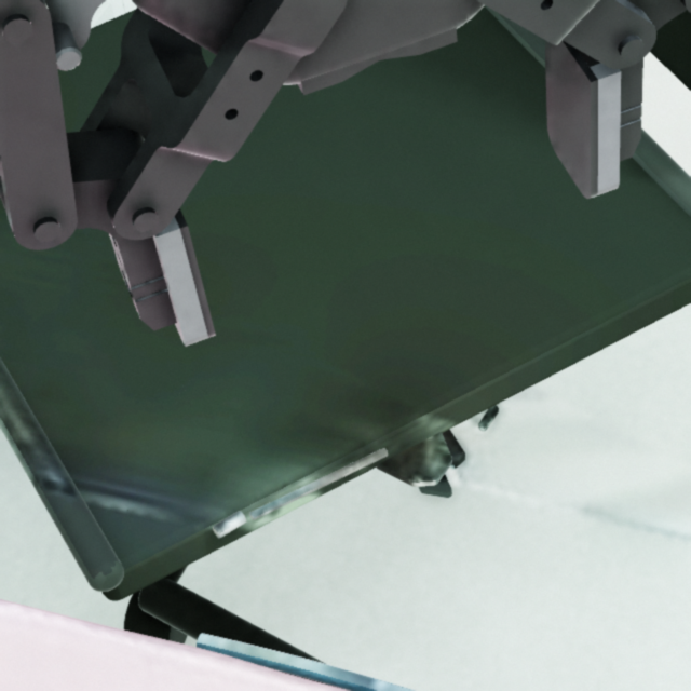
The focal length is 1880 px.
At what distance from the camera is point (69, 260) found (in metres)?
1.215

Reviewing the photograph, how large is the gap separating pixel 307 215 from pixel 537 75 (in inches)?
7.62

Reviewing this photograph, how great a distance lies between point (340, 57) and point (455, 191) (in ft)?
2.887

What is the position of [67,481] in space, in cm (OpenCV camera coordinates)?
(-16.3, 7.9, 110.1)

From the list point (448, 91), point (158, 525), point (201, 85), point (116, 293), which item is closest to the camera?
point (201, 85)

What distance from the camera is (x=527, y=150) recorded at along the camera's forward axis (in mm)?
1236

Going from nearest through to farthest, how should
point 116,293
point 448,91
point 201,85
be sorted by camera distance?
1. point 201,85
2. point 116,293
3. point 448,91

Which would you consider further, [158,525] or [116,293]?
[116,293]

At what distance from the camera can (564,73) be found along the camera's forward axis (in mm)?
388

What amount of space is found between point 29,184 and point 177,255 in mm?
40

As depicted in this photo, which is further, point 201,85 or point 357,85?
point 357,85

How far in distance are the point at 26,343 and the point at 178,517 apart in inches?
6.74

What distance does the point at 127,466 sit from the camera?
1.108m

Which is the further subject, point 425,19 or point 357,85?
point 357,85

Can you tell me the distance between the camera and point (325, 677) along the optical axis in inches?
28.07

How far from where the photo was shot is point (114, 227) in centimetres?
35.3

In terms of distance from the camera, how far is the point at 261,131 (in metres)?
1.272

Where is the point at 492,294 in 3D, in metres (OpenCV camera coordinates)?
(0.091, -0.032, 1.163)

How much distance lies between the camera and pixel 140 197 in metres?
0.350

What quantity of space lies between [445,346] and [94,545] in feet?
0.799

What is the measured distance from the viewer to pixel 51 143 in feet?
1.089

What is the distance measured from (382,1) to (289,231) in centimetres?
87.6

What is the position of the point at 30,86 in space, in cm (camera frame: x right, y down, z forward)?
(-5.4, -4.4, 32.1)
